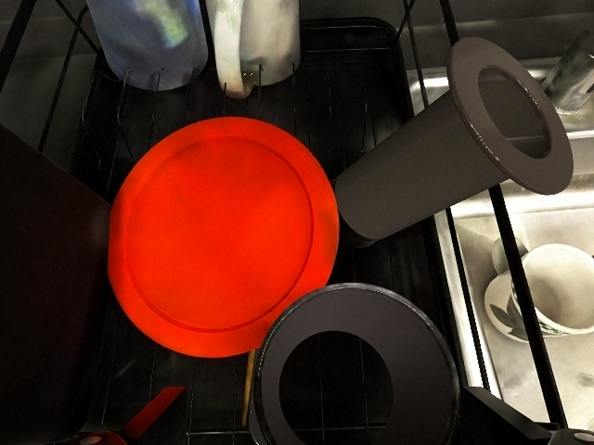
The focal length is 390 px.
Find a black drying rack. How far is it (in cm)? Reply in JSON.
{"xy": [548, 374], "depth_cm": 16.5}
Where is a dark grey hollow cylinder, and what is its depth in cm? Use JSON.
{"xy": [416, 388], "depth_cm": 16.7}
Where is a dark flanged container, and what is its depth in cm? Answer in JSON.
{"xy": [457, 157], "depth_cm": 17.7}
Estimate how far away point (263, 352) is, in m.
0.123
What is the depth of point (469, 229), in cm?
45.9
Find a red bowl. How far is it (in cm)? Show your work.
Pixel: (253, 253)
Edges: (129, 318), (308, 150)
Span in pixels = √((308 - 129)² + (318 - 150)²) = 245 px
Real span ≈ 15.6 cm
Distance from the camera = focal length × real span / span in pixels = 390 × 15.6 / 245 = 24.8 cm
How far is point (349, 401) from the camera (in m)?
0.259
